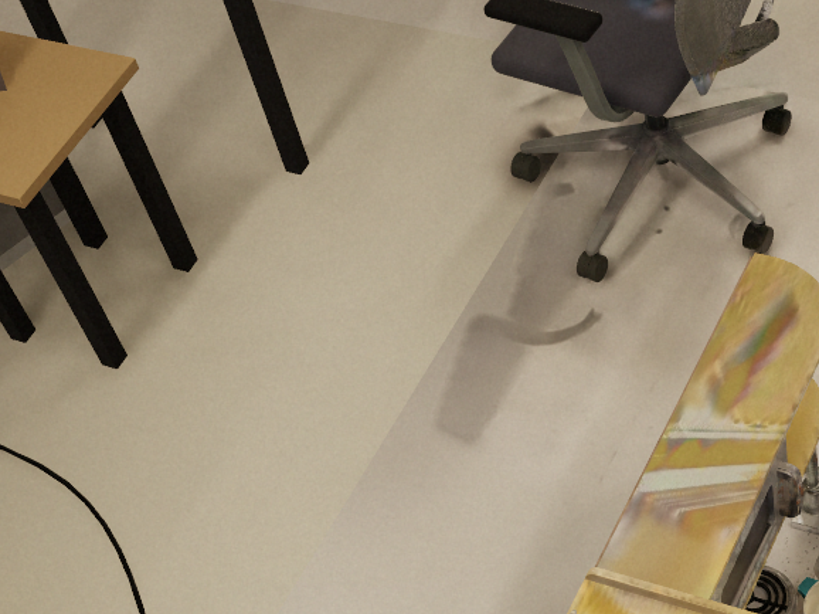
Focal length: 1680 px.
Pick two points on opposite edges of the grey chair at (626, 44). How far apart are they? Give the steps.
Actual span ~ 64.1 cm
Endpoints: (491, 55), (779, 32)
Span in the image = sqrt((779 - 491)**2 + (55 - 32)**2) = 289 px
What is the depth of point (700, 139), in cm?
412.4
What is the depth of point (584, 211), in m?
4.04
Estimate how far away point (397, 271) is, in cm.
401.8
